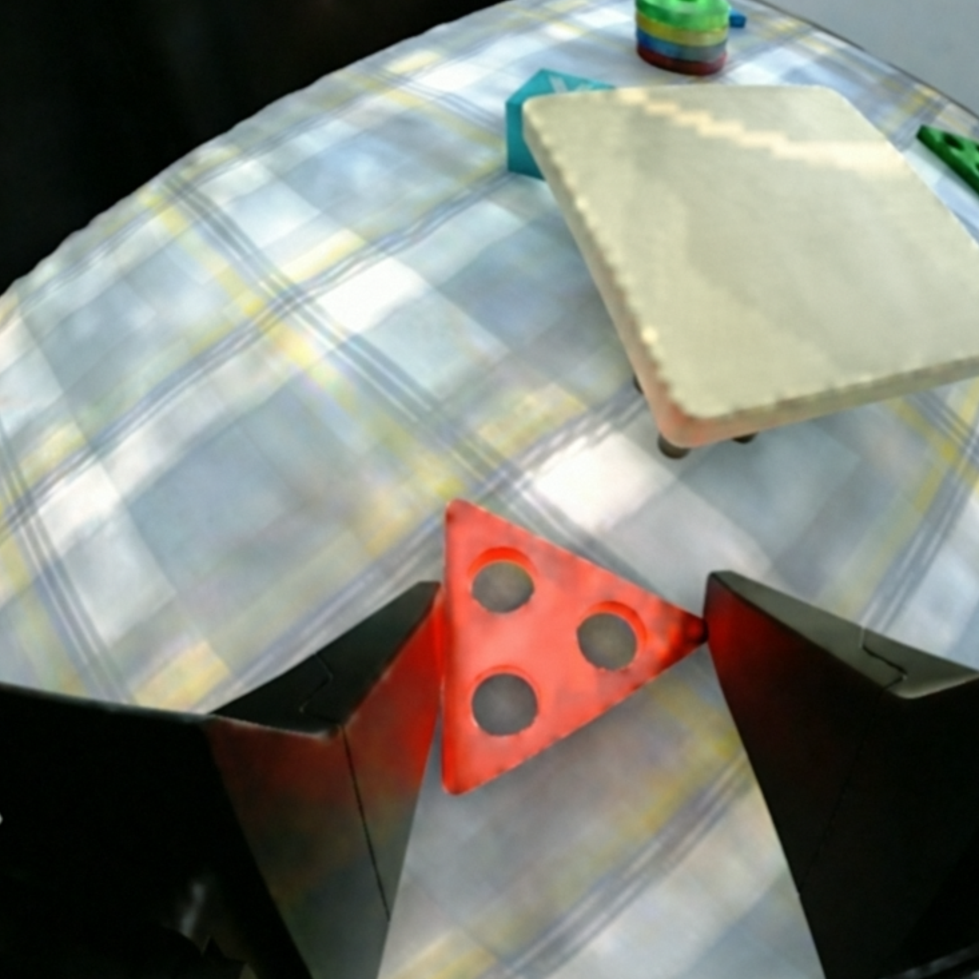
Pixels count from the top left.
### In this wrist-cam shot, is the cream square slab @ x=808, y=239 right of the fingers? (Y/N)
Y.

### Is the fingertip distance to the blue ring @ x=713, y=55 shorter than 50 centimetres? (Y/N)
Y.

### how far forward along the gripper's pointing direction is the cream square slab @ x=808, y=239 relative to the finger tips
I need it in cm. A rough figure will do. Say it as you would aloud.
Four centimetres.

